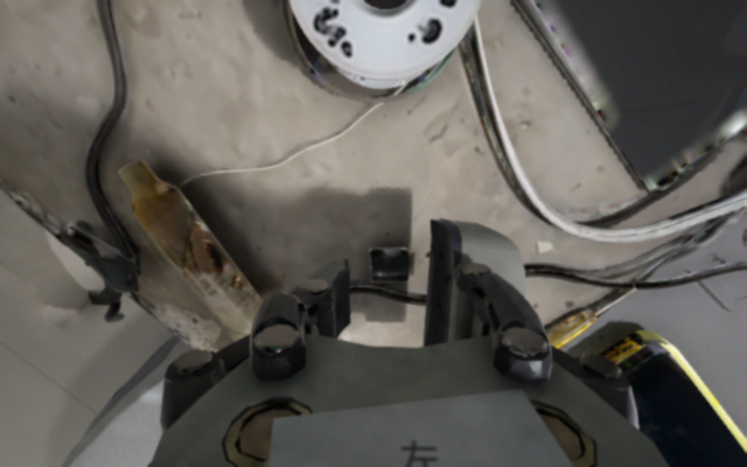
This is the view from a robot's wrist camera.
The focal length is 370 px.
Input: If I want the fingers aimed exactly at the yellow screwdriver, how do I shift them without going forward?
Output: 8.0cm to the right / 2.8cm down
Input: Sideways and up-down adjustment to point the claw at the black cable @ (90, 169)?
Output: 11.8cm to the left / 4.3cm up
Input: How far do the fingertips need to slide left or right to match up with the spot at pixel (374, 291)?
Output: 0.5cm to the left
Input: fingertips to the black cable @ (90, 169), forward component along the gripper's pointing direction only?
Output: 0.7cm
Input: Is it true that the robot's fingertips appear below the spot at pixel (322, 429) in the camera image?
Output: no
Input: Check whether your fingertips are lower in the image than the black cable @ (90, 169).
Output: yes
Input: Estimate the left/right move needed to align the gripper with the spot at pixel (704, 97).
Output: 12.0cm to the right
